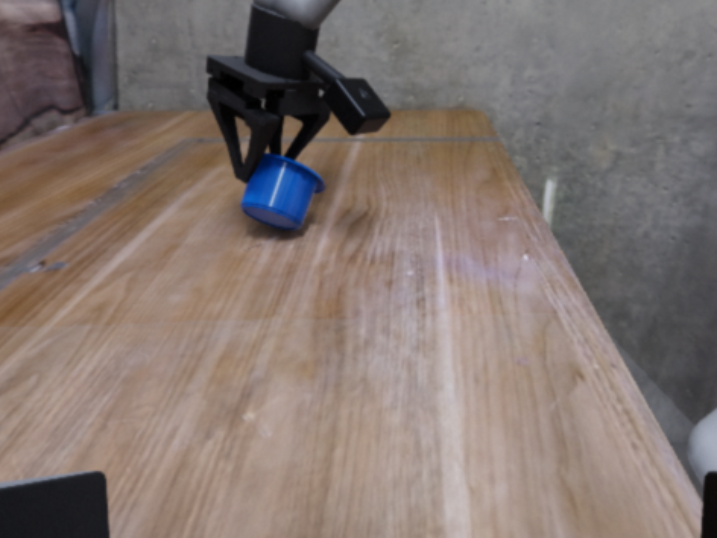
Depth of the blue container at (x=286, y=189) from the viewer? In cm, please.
46.7 cm
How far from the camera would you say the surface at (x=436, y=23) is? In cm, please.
92.1 cm
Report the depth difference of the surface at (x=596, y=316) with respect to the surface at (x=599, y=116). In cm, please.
-59.9 cm
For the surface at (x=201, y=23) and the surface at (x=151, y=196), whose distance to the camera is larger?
the surface at (x=201, y=23)
